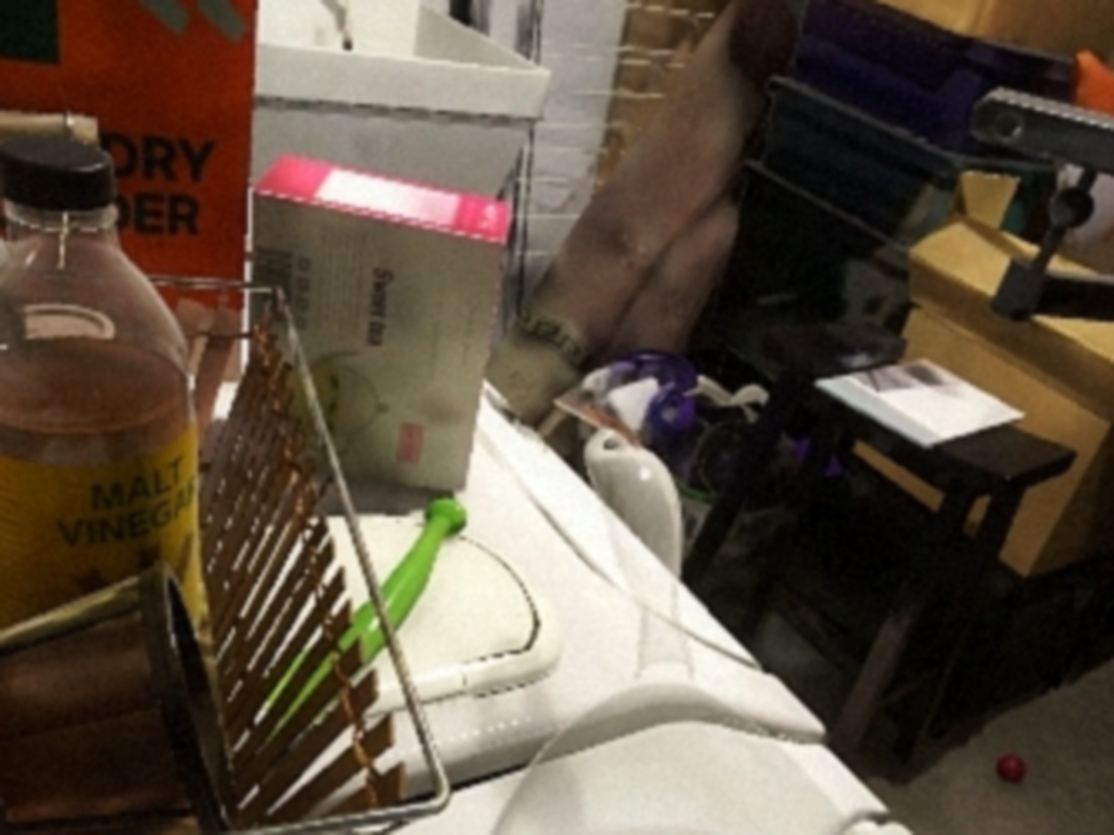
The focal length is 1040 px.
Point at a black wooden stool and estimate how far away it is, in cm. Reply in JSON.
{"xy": [1031, 457], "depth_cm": 147.1}
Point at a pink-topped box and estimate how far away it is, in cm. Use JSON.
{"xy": [350, 269], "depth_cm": 49.4}
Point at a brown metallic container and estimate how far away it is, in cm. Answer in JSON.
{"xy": [98, 712], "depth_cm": 27.5}
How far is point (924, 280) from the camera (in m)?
1.847
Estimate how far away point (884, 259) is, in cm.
198.2
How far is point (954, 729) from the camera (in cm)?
204.5
